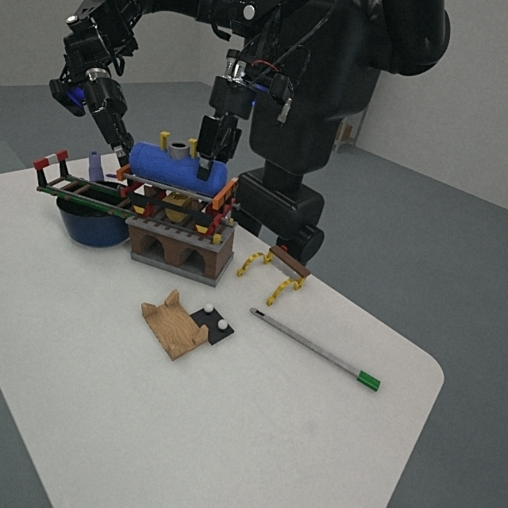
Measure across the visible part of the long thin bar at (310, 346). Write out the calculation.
Real size: about 27.2 cm
Opposite edges: (249, 309), (379, 387)
Apparent size = sqrt((379 - 249)^2 + (387 - 309)^2) = 152 px
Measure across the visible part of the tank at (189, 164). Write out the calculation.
Real size: about 16.8 cm
Opposite edges: (140, 150), (227, 175)
Apparent size = sqrt((227 - 140)^2 + (175 - 150)^2) = 91 px
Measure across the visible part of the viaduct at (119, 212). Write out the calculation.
Real size: about 46.6 cm
Opposite edges: (37, 179), (232, 259)
Apparent size = sqrt((232 - 37)^2 + (259 - 179)^2) = 211 px
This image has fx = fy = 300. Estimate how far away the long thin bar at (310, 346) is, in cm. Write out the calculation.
Distance = focal length * real size / apparent size = 300 * 27.2 / 152 = 53.7 cm
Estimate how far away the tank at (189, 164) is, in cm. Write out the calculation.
Distance = focal length * real size / apparent size = 300 * 16.8 / 91 = 55.4 cm
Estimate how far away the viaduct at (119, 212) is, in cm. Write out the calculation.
Distance = focal length * real size / apparent size = 300 * 46.6 / 211 = 66.3 cm
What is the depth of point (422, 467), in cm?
113.8
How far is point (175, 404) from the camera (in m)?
0.468
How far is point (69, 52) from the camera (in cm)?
60.8
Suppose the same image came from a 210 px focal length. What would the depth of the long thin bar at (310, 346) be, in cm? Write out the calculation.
Distance = focal length * real size / apparent size = 210 * 27.2 / 152 = 37.6 cm
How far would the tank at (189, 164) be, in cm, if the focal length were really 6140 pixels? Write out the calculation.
Distance = focal length * real size / apparent size = 6140 * 16.8 / 91 = 1133.5 cm
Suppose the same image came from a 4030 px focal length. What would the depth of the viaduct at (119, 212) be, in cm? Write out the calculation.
Distance = focal length * real size / apparent size = 4030 * 46.6 / 211 = 890.0 cm
